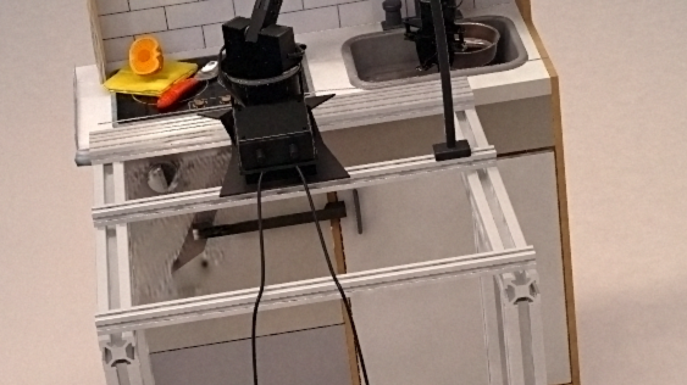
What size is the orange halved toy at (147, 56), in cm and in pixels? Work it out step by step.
True span ≈ 4.7 cm
Edge pixels: (129, 56), (163, 56)
Span in pixels = 163 - 129 = 34 px
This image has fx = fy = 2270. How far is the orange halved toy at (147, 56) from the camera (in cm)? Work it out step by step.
Depth = focal length * true span / span in pixels = 2270 * 4.7 / 34 = 313.8 cm
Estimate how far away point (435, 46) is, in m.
3.12
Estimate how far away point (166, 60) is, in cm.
321.2
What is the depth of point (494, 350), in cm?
280.4
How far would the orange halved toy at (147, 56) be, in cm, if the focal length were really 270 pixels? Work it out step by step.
Depth = focal length * true span / span in pixels = 270 * 4.7 / 34 = 37.3 cm
